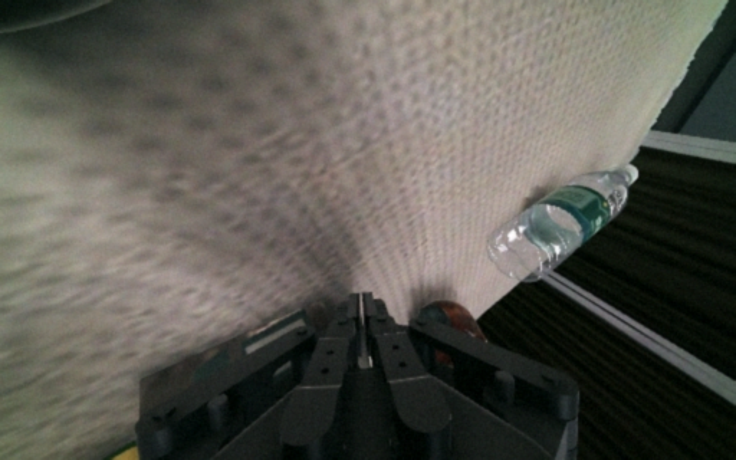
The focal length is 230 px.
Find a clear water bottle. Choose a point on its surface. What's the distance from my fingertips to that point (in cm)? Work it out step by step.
Where the fingertips would meet: at (361, 312), depth ≈ 14.7 cm
Clear water bottle: at (531, 242), depth ≈ 21.1 cm
Forward = object depth - fingertip depth = 21.1 - 14.7 = 6.4 cm
Right of the fingertips ≈ 15.6 cm
Down from the fingertips ≈ -4.1 cm
Straight-line distance = sqrt(forward^2 + right^2 + down^2) = sqrt(6.4^2 + 15.6^2 + (-4.1)^2) = 17.4 cm
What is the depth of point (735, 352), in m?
0.447
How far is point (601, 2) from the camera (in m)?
0.158
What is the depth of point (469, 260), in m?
0.270
